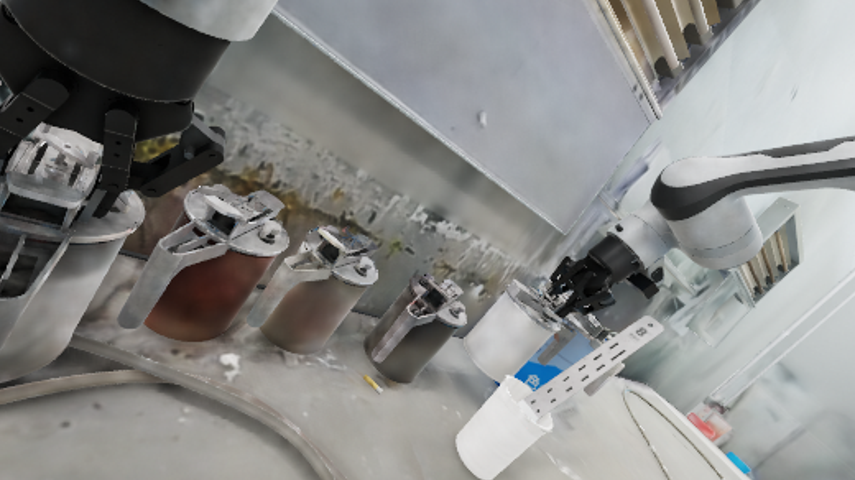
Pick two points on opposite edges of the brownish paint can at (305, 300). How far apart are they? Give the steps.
Actual span ≈ 17.8 cm
Endpoints: (272, 341), (359, 235)
Span in the image = √((359 − 272)² + (341 − 235)²) = 137 px
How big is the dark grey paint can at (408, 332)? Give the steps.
Actual span ≈ 18.0 cm
Endpoints: (376, 368), (454, 282)
Span in the image = √((454 − 376)² + (368 − 282)²) = 116 px
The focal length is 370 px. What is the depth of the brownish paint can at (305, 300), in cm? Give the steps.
Distance = focal length × actual span ÷ span in the image = 370 × 17.8 ÷ 137 = 48.1 cm
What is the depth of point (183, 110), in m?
0.204
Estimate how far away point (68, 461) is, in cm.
26.8
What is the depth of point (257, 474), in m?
0.342
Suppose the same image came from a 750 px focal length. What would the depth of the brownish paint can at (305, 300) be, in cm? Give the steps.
Distance = focal length × actual span ÷ span in the image = 750 × 17.8 ÷ 137 = 97.4 cm
